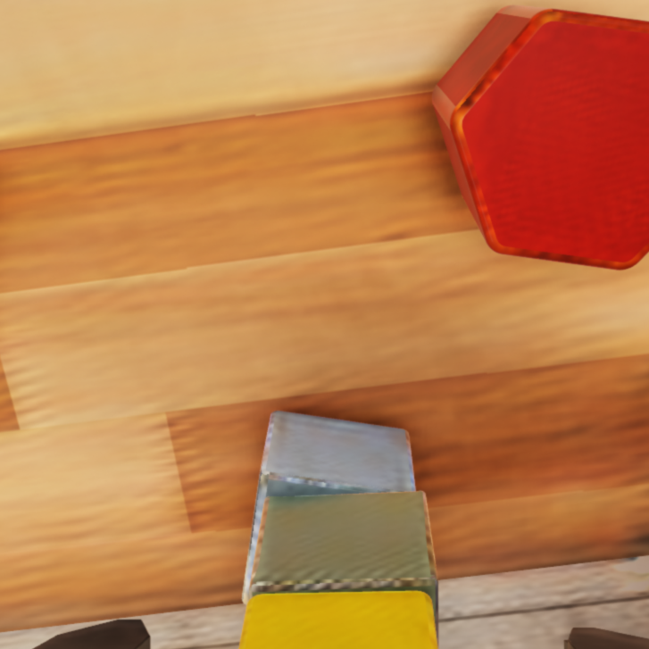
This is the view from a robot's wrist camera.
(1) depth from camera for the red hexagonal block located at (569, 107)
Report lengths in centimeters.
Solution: Close to 14.6 cm.
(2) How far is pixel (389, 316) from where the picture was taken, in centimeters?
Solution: Looks like 20.1 cm.
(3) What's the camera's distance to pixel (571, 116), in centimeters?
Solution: It's 14.7 cm away.
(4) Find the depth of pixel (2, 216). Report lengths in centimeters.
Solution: 19.7 cm or so.
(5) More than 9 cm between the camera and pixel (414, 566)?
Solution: Yes
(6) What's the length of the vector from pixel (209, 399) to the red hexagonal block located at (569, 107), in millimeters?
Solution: Close to 100 mm.
